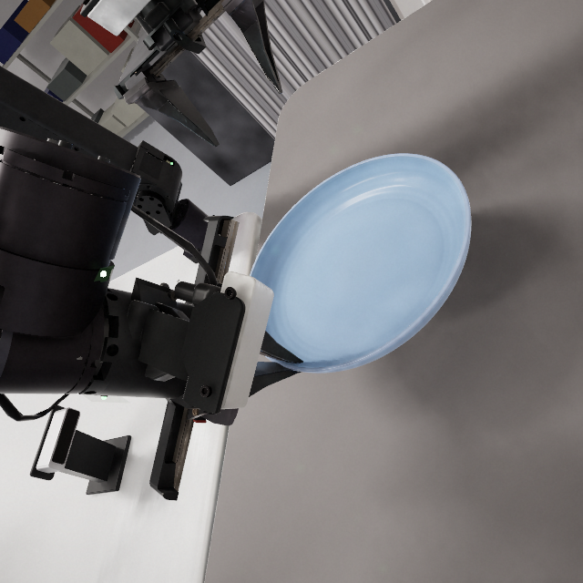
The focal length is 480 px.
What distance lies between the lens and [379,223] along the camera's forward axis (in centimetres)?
39.8

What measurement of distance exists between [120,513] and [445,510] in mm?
381

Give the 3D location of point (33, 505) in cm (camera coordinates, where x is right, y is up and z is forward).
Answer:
(-35.8, -29.6, 66.7)

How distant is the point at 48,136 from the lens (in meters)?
0.55

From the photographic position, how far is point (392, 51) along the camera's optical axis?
0.67 metres

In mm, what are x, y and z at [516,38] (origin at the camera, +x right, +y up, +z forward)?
(244, 274, 523)

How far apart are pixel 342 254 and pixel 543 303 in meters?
0.16

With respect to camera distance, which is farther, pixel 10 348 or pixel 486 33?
pixel 486 33

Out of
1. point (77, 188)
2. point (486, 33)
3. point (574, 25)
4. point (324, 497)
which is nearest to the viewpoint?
point (77, 188)

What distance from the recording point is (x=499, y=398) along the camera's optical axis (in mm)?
346

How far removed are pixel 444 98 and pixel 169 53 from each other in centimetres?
30.8

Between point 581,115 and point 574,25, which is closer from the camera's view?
point 581,115

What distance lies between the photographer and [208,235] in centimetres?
29.3

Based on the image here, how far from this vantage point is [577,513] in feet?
0.94

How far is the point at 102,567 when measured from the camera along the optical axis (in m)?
0.52

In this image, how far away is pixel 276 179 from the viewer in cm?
70.2

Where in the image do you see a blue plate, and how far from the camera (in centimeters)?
(373, 222), 40.3 centimeters

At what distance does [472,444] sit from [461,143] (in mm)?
307
